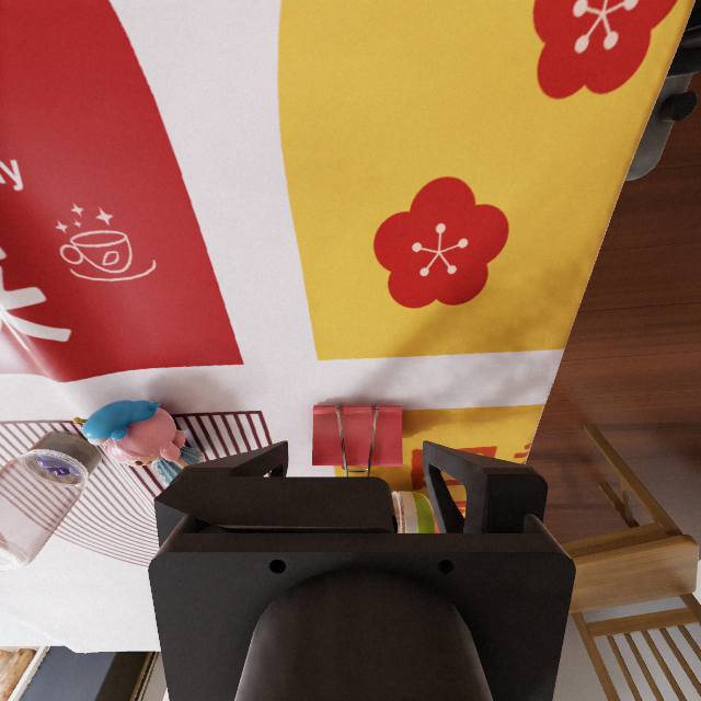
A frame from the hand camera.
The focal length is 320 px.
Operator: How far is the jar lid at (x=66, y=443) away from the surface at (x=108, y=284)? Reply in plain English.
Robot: Somewhere around 4.6 inches.
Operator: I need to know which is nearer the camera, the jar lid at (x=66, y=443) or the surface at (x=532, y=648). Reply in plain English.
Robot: The surface at (x=532, y=648), it seems.
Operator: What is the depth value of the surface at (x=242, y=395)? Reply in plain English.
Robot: The camera is 7.1 inches from the surface at (x=242, y=395).
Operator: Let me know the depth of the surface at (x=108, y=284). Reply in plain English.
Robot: 5.6 inches from the camera.
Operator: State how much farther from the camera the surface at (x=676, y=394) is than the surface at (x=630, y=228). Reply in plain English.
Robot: 13.2 inches, approximately.
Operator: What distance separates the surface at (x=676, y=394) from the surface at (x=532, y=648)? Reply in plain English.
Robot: They're about 63.3 inches apart.
